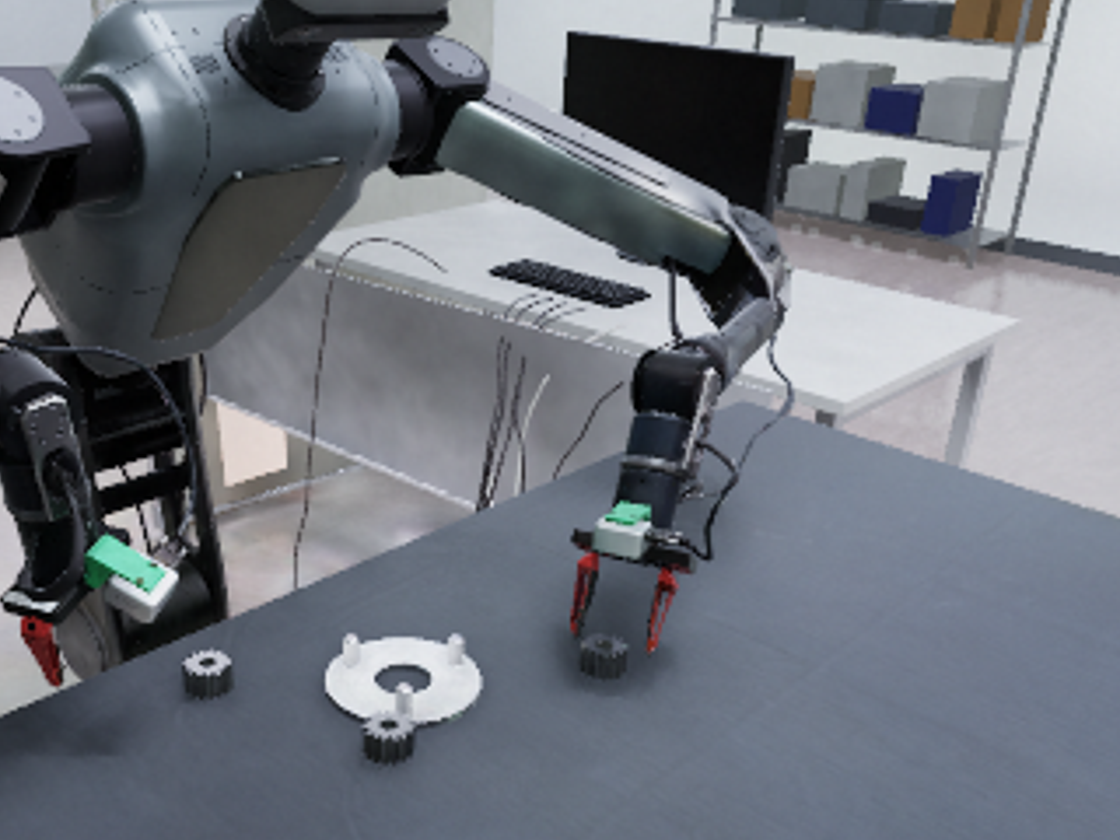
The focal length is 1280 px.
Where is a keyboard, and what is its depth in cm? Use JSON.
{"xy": [589, 288], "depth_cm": 273.4}
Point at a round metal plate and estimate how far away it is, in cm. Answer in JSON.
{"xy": [376, 659], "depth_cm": 115.0}
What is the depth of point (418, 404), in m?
2.652
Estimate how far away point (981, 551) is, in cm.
140.4
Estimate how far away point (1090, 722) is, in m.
1.111
